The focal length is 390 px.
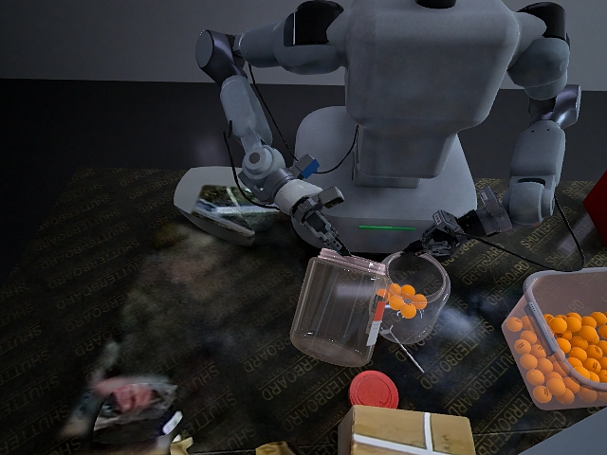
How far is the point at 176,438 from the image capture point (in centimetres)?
95.3

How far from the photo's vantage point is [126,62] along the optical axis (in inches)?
79.43

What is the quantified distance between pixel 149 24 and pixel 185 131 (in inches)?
22.20

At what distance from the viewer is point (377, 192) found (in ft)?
3.804

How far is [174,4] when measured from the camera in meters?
1.798

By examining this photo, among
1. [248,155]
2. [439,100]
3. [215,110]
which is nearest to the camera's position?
[439,100]

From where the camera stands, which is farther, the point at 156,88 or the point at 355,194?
the point at 156,88

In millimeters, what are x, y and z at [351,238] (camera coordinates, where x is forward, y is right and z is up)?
(1180, 143, -33)

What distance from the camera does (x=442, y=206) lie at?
113.2 centimetres

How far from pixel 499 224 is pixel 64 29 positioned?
2.119 metres

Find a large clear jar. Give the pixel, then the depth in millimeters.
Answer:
[351,294], 748 millimeters

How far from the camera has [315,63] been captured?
0.750m

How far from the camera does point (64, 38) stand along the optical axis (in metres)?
1.939

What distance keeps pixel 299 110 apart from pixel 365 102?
1179 millimetres

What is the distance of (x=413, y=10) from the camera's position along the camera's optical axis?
692mm

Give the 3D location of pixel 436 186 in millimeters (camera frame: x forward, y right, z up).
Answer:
(1178, 398, 123)

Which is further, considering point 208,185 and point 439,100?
point 208,185

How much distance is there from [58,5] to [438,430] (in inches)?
88.89
